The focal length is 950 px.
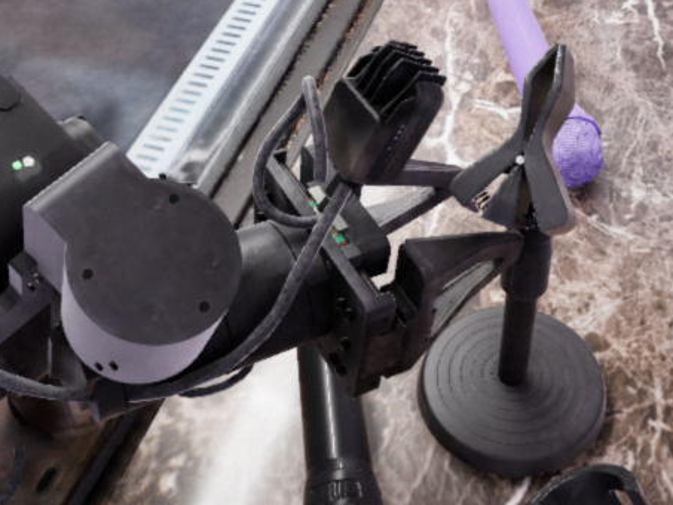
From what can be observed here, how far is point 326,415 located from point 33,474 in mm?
168

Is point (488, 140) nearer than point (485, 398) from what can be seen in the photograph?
No

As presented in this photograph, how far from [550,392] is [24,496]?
304mm

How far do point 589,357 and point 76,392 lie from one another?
1.068 ft

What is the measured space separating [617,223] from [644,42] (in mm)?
200

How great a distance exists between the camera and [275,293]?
1.280 ft

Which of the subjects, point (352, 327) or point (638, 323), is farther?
point (638, 323)

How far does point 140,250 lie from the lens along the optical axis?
1.002 feet

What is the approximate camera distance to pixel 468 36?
79.8 cm

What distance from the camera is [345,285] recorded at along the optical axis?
1.266ft

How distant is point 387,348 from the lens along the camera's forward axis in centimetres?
40.0

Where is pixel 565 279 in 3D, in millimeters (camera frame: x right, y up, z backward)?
(151, -18, -635)

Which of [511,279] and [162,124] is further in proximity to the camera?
[162,124]

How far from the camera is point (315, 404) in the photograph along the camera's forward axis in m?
0.545

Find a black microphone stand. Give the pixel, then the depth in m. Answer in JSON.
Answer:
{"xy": [526, 416], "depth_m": 0.553}

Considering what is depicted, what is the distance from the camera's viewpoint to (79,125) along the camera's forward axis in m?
0.404

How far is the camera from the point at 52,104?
2.545 ft

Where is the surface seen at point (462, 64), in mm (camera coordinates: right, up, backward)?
(103, 154, -776)

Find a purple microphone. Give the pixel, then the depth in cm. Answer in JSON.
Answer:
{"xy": [510, 23], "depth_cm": 75.6}
